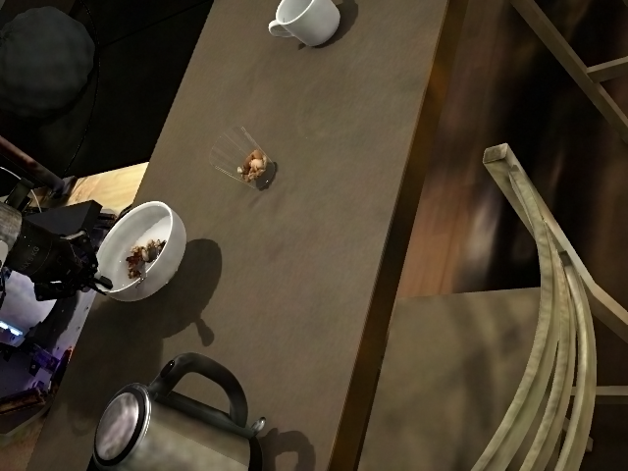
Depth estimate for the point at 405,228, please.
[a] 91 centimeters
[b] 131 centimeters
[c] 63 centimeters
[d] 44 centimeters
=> b
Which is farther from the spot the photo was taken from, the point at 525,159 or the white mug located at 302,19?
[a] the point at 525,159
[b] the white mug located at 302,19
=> a
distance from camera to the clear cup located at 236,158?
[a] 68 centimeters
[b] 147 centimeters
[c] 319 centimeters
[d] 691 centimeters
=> b
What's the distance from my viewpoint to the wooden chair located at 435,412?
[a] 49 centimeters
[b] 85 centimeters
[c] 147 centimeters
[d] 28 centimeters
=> c
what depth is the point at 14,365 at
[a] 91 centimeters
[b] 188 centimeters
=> b
